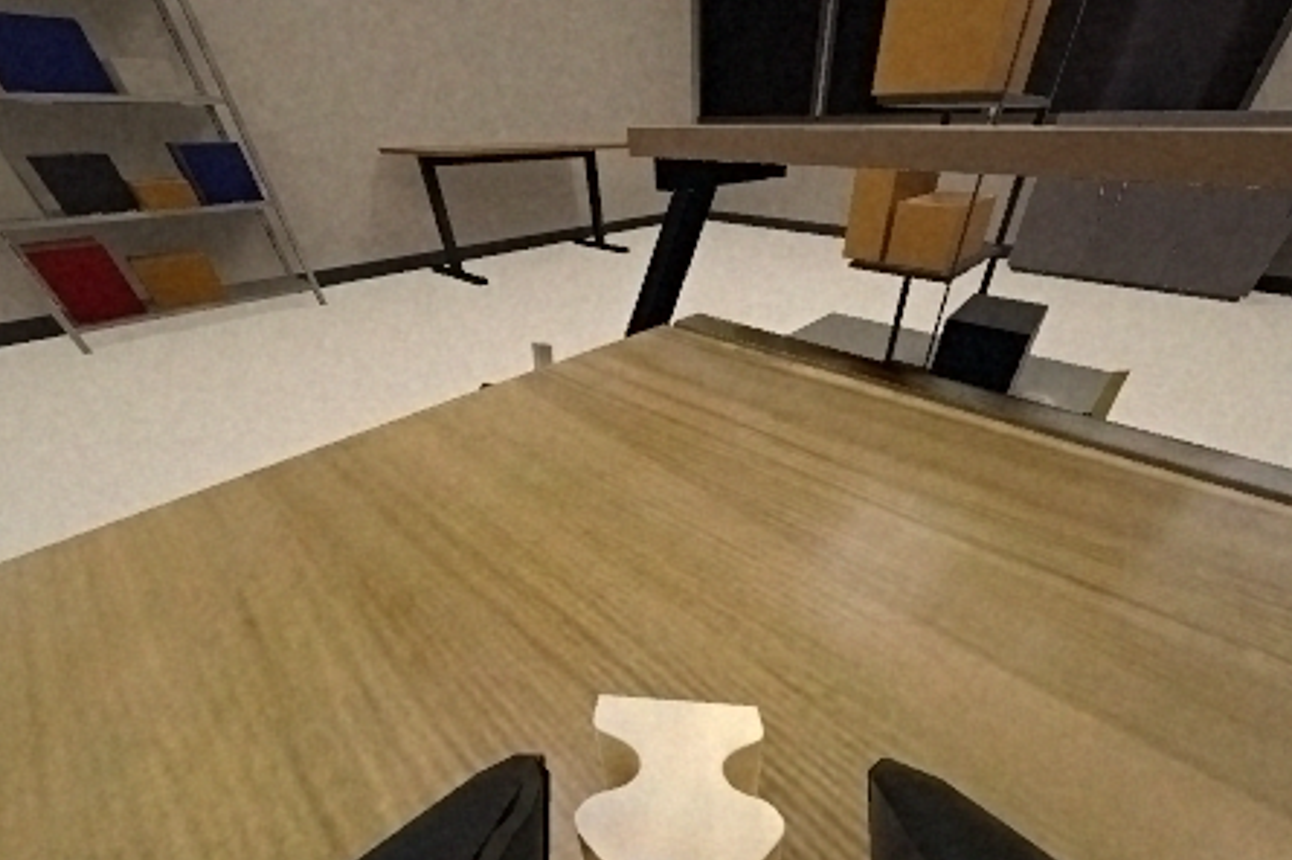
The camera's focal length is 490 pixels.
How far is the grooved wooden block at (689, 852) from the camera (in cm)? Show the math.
Real size ≈ 3.2 cm
Endpoints: (581, 844), (781, 859)
Apparent size = √((781 - 581)² + (859 - 844)²) = 201 px
Depth = focal length × real size / apparent size = 490 × 3.2 / 201 = 7.8 cm
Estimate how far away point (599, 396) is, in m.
0.306
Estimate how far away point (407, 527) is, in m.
0.207
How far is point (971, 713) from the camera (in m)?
0.142
